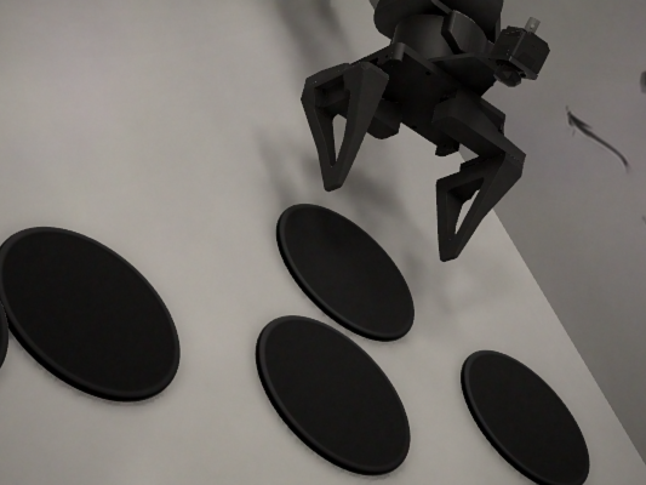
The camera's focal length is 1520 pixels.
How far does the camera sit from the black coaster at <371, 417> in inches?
35.1 inches.
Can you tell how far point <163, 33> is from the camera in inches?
41.3 inches.
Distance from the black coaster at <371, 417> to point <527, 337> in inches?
9.5 inches.
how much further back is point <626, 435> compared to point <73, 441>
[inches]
14.6 inches.
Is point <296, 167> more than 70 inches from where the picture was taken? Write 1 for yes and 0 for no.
0
